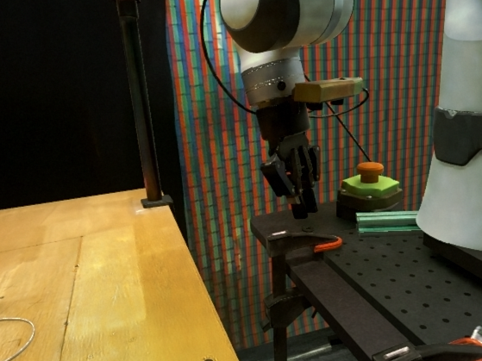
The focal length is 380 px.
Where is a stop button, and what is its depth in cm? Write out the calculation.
Location: (374, 196)
Endpoints: (337, 198), (399, 182)
Size in the image = sqrt((399 - 337)**2 + (198 - 182)**2) = 64 px
Actual size ~ 9.9 cm
Depth = focal length * actual size / size in the image = 380 * 9.9 / 64 = 58.8 cm
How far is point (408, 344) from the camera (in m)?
0.28
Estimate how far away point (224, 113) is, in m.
1.10
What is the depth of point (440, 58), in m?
1.30
